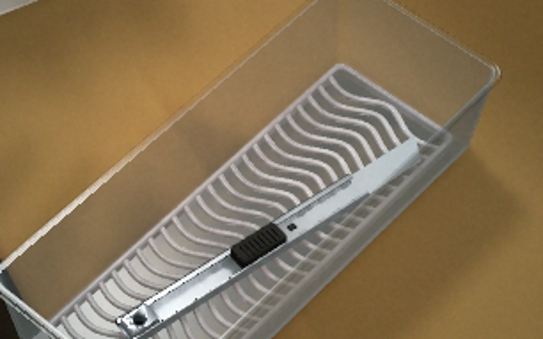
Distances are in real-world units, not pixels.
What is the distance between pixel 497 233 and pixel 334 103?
12.2 centimetres

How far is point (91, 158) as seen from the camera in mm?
1027

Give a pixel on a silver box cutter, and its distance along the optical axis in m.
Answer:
(141,320), 0.948 m

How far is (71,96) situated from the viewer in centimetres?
105.5

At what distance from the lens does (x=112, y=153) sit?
103.0cm

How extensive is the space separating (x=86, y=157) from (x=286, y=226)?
0.127 metres

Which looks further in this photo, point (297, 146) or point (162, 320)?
point (297, 146)

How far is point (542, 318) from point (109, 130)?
0.268m

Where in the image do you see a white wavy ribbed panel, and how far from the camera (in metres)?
(87,293), 0.960 metres

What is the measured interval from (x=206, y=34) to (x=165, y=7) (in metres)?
0.033

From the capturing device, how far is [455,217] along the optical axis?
100.7 cm

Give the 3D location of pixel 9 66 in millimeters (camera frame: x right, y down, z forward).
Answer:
(-155, -61, 1068)

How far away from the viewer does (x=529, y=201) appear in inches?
39.96

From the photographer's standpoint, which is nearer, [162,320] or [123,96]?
[162,320]

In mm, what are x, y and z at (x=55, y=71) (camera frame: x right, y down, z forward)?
(-127, -58, 1066)

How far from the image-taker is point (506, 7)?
1.104m

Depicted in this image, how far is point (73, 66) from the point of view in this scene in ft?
3.506

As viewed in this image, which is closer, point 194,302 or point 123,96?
point 194,302

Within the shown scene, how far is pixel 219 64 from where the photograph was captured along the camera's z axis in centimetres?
107.2
